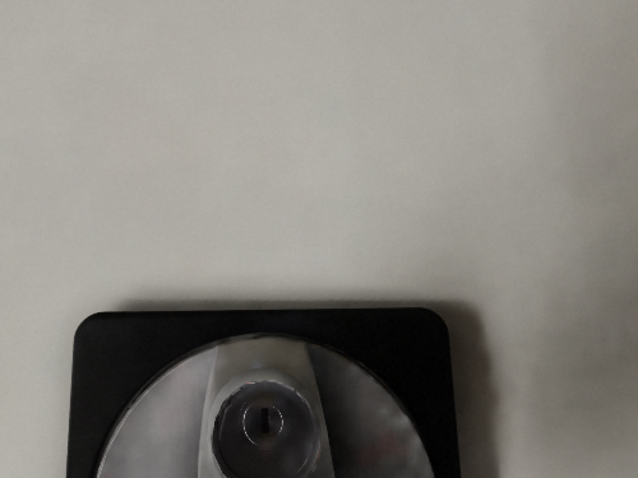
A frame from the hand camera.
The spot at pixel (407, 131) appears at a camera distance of 10.9 cm.
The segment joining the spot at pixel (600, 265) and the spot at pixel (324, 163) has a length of 7.4 cm.
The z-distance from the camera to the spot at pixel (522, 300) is 10.7 cm.
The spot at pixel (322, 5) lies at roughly 11.1 cm from the camera.
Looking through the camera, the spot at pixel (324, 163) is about 10.4 cm away.
